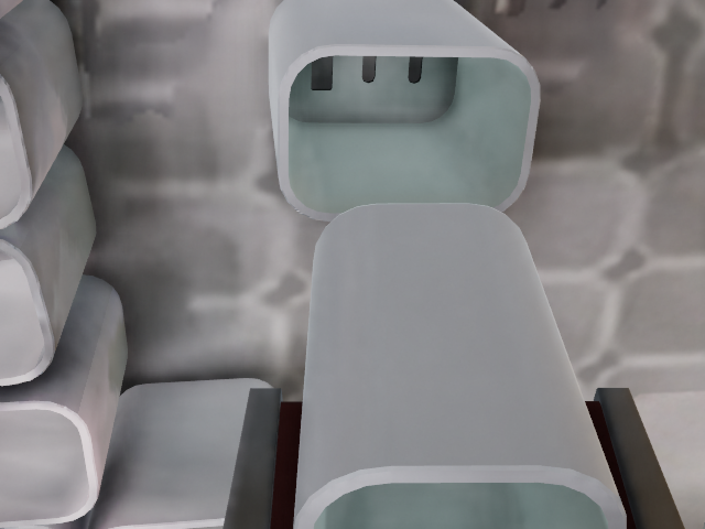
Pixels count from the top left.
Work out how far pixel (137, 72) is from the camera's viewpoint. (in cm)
About 17.8cm.
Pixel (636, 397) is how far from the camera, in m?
About 0.236m.
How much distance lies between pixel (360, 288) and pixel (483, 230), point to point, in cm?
About 2.0cm.
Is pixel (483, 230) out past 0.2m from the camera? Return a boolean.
False
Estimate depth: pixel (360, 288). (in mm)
About 96mm.
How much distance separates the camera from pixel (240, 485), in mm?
About 83mm.
